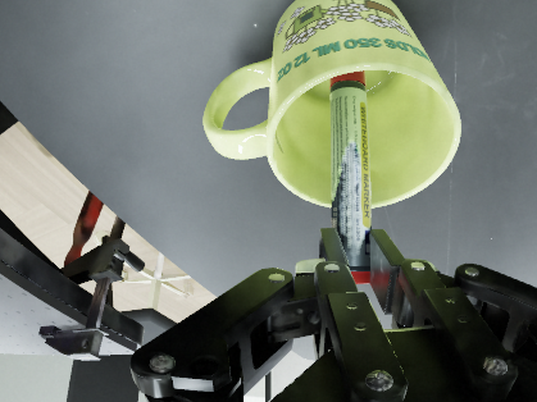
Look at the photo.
[request] How should I move, left or right, to get my gripper in line with the yellow green cup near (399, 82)?
[reply] right
[request] In the wrist cam, what up/down offset separates the end effector's pointing axis from the yellow green cup?
[reply] 7.5 cm up
[request] Depth reading at the yellow green cup?
[reply] 22.5 cm
